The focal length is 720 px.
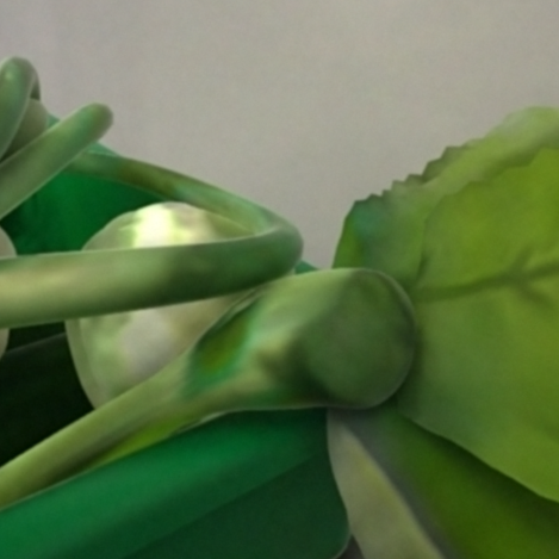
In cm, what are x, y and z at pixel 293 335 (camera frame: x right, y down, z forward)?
(0.2, 0.9, 11.7)

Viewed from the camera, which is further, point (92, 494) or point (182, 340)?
point (182, 340)

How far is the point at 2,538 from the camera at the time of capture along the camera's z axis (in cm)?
10.4

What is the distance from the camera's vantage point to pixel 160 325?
137 millimetres

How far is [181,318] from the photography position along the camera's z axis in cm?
13.8

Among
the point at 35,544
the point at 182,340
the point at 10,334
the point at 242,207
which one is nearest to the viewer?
the point at 35,544

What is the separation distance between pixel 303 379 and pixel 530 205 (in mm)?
47

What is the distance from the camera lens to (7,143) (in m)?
0.136

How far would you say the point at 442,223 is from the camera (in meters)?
0.127

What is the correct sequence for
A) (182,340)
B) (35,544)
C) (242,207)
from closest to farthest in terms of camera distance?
(35,544) → (182,340) → (242,207)

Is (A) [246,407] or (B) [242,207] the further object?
(B) [242,207]

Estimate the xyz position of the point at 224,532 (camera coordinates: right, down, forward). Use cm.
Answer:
(-1.1, 5.0, 14.6)

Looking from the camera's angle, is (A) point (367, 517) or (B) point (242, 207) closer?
(A) point (367, 517)

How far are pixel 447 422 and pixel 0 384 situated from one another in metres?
0.107

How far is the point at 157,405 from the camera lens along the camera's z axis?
122mm

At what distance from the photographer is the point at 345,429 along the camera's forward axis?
12.5 cm

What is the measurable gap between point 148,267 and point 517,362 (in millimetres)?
60

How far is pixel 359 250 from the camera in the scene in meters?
0.133

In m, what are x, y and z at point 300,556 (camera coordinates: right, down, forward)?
(0.005, 0.063, 0.169)

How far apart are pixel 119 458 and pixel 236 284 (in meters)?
0.034

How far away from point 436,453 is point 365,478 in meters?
0.013

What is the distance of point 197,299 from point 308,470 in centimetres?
5.7

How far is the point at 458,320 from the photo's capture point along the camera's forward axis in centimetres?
12.0
